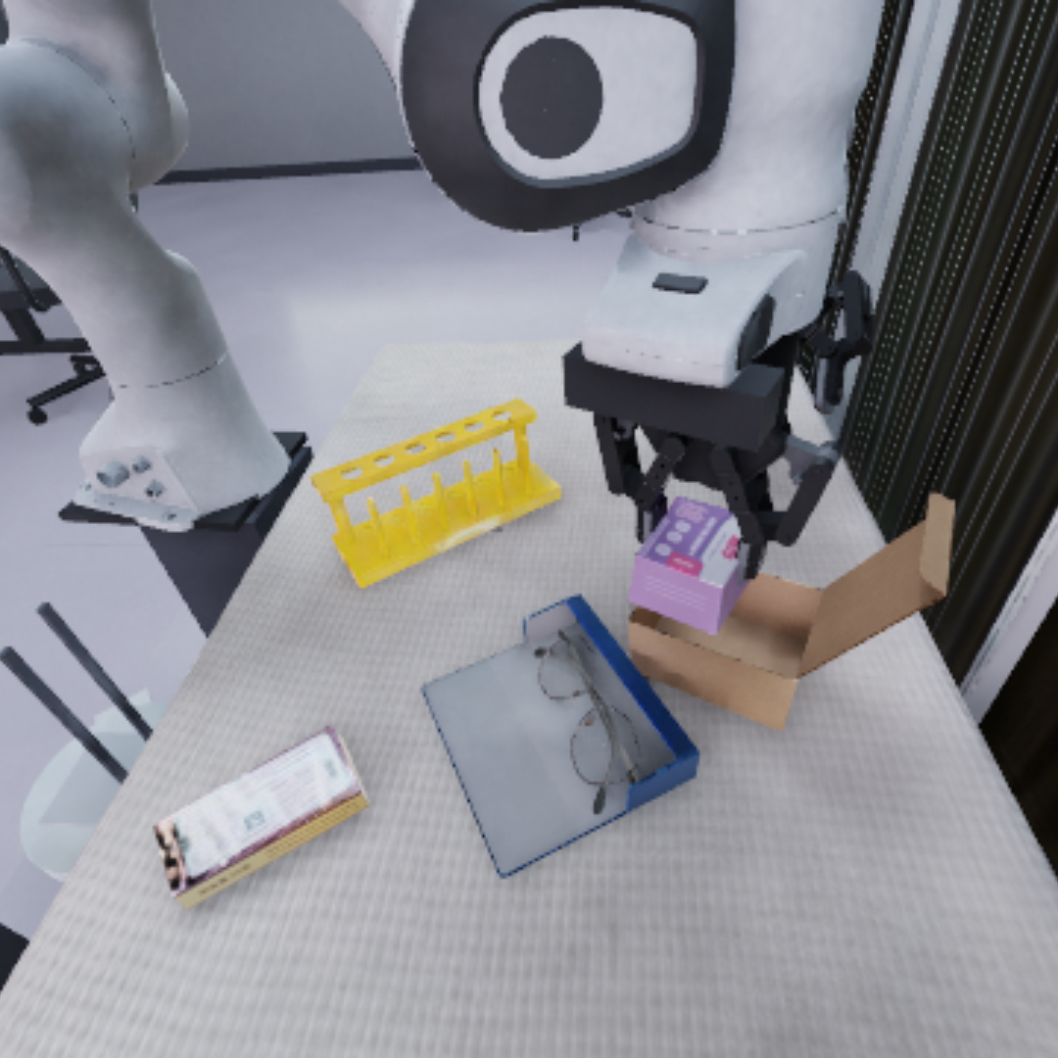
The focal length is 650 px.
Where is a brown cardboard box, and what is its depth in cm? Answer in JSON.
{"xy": [915, 568], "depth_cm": 36.5}
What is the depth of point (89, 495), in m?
0.695
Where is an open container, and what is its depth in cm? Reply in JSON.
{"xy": [527, 730], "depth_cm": 45.5}
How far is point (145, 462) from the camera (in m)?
0.630
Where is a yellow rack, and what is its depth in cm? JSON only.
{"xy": [365, 545], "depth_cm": 59.8}
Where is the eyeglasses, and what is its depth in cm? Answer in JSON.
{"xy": [595, 736], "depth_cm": 43.3}
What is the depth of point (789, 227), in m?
0.252
